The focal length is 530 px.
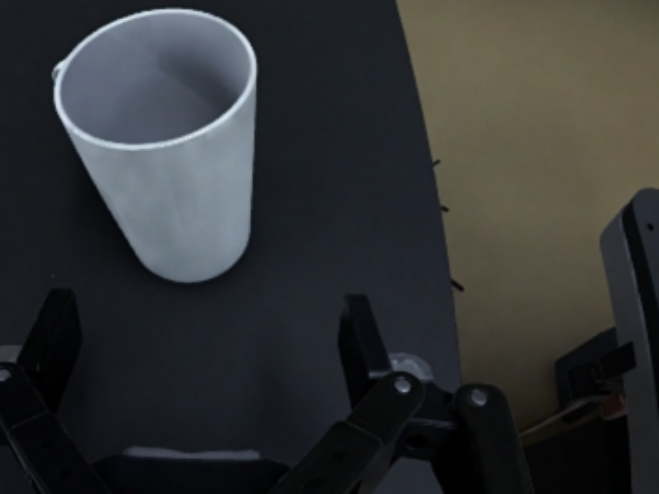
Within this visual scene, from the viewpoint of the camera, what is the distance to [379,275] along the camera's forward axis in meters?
0.30

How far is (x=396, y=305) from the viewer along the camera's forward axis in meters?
0.29

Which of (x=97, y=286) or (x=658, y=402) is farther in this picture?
(x=97, y=286)

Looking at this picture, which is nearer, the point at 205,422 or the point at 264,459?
the point at 264,459

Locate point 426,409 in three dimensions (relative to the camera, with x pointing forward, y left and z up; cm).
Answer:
(13.0, -2.5, -4.1)

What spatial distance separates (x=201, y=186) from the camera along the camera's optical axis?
205mm

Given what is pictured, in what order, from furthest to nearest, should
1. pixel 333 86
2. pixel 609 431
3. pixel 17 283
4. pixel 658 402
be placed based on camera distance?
pixel 609 431
pixel 333 86
pixel 17 283
pixel 658 402

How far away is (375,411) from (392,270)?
18.4cm

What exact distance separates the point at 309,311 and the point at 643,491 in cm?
20.4

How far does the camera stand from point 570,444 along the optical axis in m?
0.67

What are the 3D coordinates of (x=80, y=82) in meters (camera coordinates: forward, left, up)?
(0.206, 0.108, 0.071)

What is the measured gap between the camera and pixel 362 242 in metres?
0.31

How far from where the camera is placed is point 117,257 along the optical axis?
28.9 cm

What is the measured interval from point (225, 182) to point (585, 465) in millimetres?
646

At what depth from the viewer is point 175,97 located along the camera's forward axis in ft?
0.84

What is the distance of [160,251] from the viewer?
24.8 centimetres

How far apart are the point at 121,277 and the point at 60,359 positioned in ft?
0.50
